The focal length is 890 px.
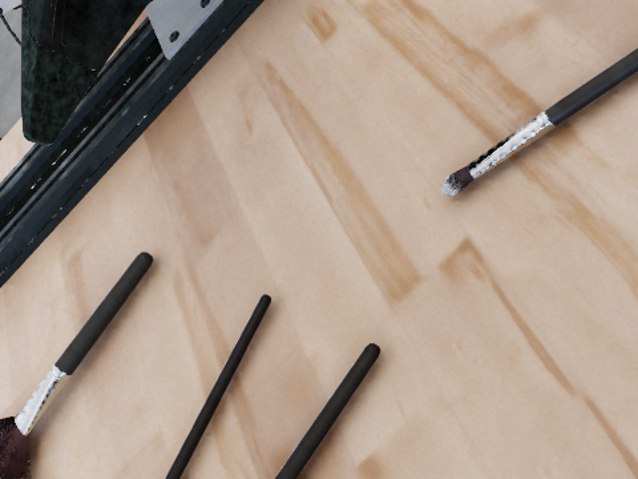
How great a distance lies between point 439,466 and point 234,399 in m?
0.12

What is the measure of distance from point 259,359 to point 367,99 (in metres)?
0.14

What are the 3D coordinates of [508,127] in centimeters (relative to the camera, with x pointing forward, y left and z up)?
(36.7, -7.9, 4.7)

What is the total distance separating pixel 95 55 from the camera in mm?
352

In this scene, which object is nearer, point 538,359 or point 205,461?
point 538,359

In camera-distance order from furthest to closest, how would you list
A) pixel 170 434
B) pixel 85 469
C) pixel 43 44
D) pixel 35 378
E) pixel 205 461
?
pixel 35 378, pixel 85 469, pixel 170 434, pixel 205 461, pixel 43 44

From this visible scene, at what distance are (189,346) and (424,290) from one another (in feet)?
0.47

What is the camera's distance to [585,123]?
34.0 cm

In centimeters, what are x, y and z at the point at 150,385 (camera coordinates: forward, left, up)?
(45.4, 8.5, -7.4)

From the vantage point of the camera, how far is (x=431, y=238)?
367mm

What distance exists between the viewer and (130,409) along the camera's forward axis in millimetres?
456

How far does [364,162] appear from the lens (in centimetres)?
42.0

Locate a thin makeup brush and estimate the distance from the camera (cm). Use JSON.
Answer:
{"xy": [242, 346], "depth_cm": 41.0}

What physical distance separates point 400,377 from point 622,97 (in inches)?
5.38

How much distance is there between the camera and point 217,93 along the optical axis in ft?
1.80

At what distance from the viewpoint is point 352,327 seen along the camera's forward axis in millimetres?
375

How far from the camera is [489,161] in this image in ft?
1.17

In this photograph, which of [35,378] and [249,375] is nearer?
[249,375]
